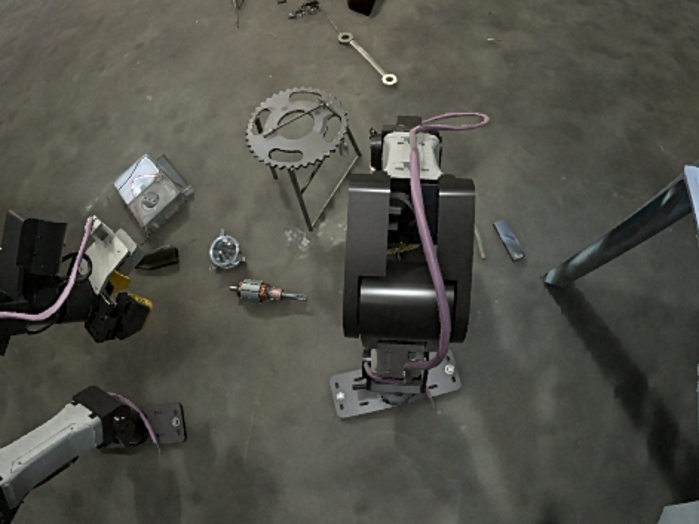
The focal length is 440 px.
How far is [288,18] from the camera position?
1.013m

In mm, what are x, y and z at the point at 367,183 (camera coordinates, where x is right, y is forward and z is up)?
(13, 305, 56)

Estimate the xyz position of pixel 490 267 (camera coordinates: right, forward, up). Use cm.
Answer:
(24.5, 73.0, -1.2)

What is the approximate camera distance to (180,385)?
0.700 metres

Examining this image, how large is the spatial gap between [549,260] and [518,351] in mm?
177

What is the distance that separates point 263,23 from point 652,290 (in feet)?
3.654

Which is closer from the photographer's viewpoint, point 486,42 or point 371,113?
point 371,113

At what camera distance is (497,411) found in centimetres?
64.2

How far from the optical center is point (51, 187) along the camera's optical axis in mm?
886

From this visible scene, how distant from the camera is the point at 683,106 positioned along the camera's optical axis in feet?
2.718

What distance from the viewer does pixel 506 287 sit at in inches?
28.15

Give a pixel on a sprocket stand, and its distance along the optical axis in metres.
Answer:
(279,110), 0.639 metres

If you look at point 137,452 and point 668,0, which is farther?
point 668,0

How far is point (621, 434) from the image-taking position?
1.968 ft

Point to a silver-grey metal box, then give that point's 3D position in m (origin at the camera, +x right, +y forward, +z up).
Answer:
(150, 181), at (-0.405, 0.812, 0.156)

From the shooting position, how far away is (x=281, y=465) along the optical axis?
0.641m

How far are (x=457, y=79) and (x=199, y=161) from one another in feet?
1.948

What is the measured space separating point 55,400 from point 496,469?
0.813 metres

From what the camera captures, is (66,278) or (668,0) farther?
(668,0)
